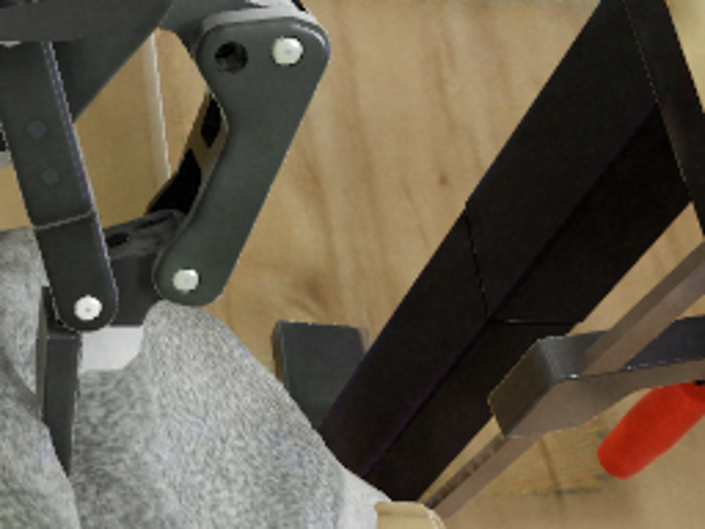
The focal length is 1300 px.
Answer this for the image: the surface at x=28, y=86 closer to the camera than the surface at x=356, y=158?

yes

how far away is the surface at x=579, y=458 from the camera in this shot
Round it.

Its depth is about 1.2 m.

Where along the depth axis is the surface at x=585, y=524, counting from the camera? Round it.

1.2 m from the camera.

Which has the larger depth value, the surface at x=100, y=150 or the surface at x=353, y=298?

The surface at x=353, y=298 is the farther one.

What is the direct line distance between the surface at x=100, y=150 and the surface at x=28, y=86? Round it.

0.5 m

